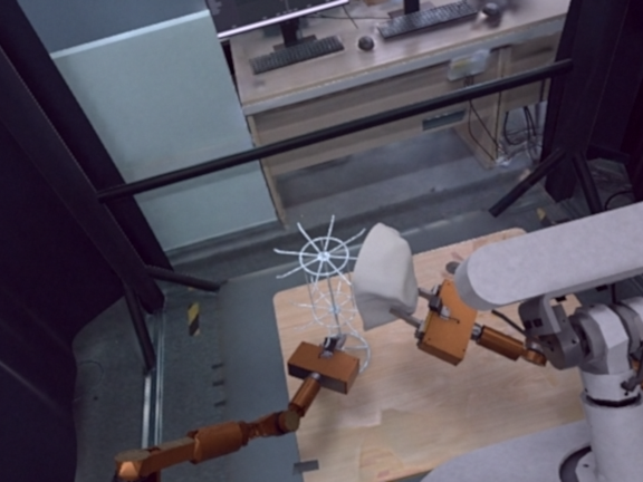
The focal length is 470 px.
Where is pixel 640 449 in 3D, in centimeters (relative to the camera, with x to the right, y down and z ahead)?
(21.2, 13.9, 31.9)

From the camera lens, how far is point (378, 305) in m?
0.98

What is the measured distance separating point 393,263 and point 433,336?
0.534ft

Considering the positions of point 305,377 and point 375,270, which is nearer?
point 375,270

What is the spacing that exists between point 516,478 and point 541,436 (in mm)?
60

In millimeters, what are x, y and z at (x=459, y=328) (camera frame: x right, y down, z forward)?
(274, 175, 939)

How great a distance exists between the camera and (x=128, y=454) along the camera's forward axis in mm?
772

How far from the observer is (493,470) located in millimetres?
382

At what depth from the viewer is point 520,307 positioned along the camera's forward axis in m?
0.36

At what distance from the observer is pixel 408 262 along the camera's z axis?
938mm

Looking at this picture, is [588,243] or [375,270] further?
[375,270]

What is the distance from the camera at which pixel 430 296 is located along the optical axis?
0.99 metres

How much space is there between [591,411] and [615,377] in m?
0.03

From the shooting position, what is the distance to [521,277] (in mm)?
324

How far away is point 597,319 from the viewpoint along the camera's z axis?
0.32m

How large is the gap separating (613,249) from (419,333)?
63.8 centimetres

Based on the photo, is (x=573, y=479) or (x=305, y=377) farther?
(x=305, y=377)
